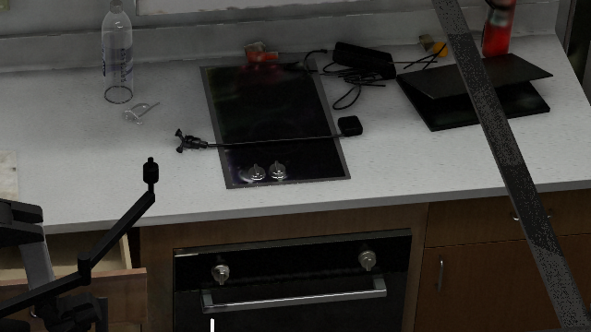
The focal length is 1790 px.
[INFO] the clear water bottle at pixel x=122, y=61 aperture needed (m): 0.08
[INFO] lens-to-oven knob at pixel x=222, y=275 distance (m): 4.40
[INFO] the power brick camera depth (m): 4.75
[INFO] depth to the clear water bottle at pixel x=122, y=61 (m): 4.52
